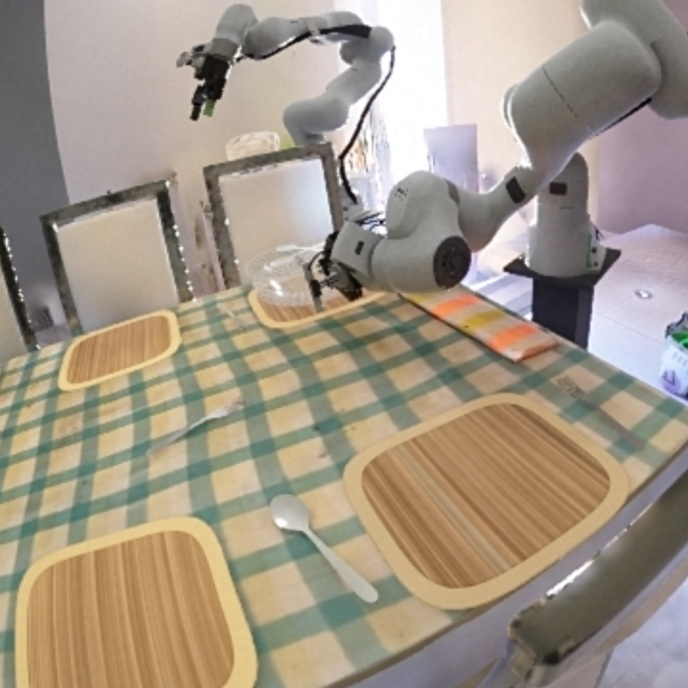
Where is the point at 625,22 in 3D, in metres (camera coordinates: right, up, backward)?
(0.311, 0.372, -0.355)

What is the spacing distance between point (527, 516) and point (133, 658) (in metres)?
0.416

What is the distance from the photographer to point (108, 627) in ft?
1.196

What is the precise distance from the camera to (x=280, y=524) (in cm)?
46.5

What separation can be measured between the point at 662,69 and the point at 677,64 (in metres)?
0.022

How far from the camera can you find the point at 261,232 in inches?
42.62

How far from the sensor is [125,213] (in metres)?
0.945

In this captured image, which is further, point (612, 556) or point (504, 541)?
point (504, 541)

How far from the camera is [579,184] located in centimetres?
73.5

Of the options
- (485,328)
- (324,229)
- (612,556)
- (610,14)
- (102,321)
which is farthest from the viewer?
(324,229)

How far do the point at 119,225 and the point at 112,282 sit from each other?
0.133 metres

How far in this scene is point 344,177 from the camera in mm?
1307

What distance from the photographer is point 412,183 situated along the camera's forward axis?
0.584 meters

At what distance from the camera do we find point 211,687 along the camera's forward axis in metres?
0.312

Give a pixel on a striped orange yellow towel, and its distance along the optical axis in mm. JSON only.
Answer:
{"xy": [527, 342], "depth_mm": 667}

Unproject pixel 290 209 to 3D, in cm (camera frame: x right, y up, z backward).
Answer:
(-13.9, 32.5, -108.8)

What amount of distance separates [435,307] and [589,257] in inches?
13.30

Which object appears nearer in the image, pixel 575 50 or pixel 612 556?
pixel 612 556
